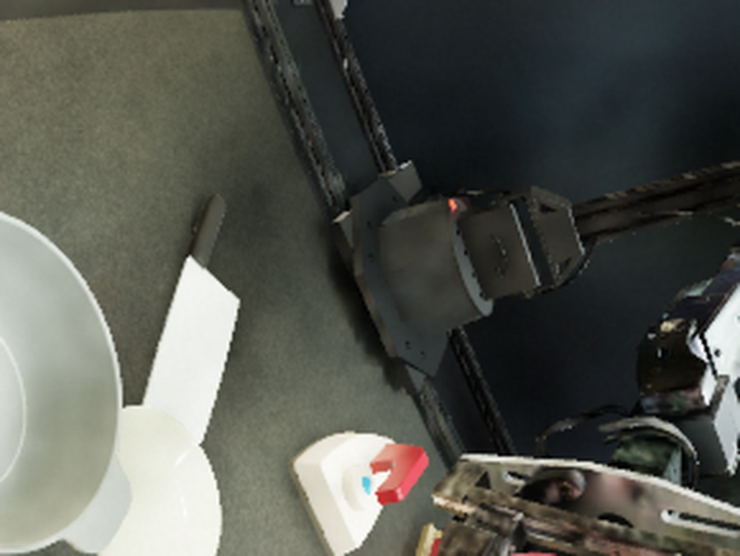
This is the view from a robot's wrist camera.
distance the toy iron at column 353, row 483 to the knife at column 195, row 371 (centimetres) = 14.1
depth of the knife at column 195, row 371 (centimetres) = 38.2
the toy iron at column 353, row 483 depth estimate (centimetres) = 43.9
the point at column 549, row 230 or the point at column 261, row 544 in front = point at column 261, row 544
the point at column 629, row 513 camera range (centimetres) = 21.9
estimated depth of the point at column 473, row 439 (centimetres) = 79.6
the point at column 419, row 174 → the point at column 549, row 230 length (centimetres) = 27.1
